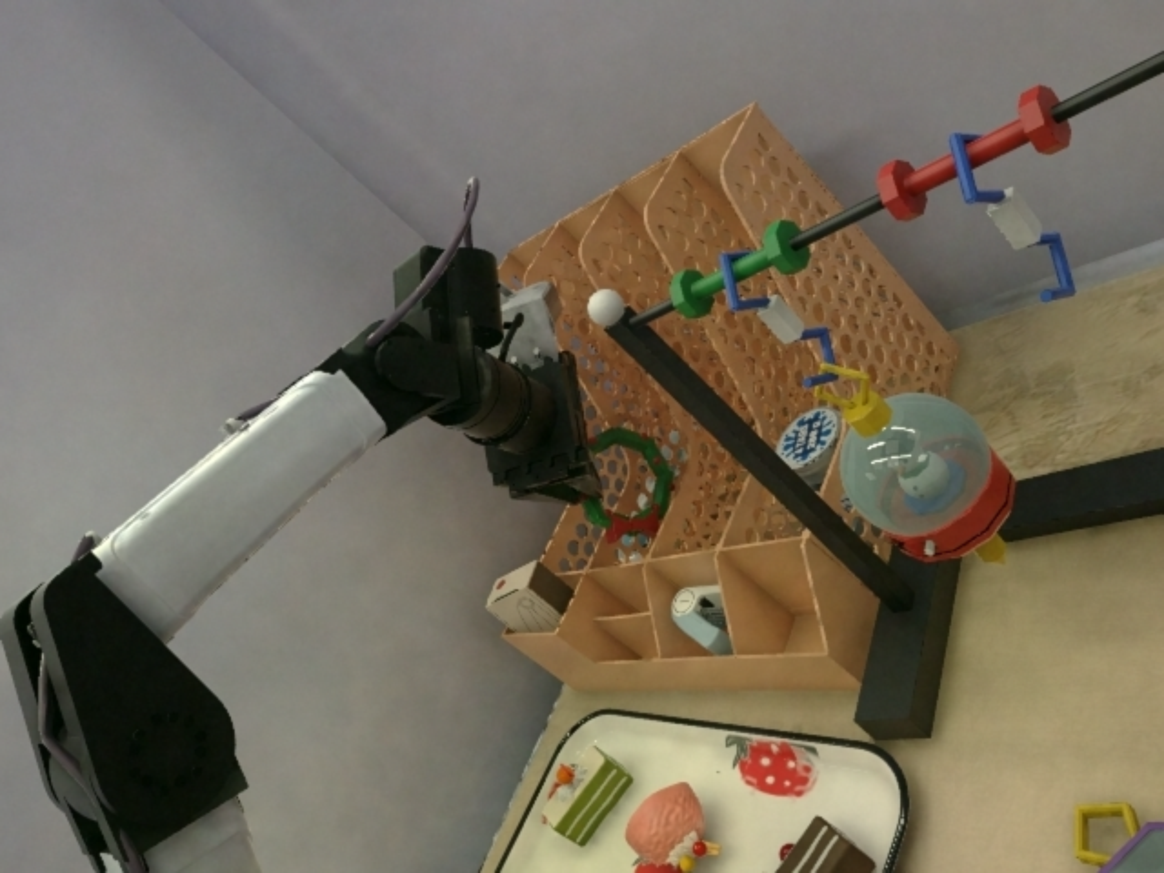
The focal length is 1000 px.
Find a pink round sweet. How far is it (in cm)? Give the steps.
Location: (655, 824)
Opposite edges: (636, 853), (703, 813)
Size in pixels = √((703 - 636)² + (853 - 813)²) = 78 px
Physical size ≈ 5.2 cm
Distance from the camera = focal length · physical size / size in pixels = 1000 · 5.2 / 78 = 66.7 cm
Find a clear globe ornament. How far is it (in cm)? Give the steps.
Location: (888, 450)
Opposite edges: (851, 369), (966, 541)
Size in pixels = √((966 - 851)² + (541 - 369)²) = 207 px
Physical size ≈ 11.4 cm
Distance from the camera = focal length · physical size / size in pixels = 1000 · 11.4 / 207 = 55.1 cm
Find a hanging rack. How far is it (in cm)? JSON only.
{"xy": [913, 672], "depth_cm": 61.5}
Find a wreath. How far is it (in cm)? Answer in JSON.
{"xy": [646, 524], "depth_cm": 82.7}
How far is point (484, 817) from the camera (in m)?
0.887
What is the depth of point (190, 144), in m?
0.862
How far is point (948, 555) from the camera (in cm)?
54.2
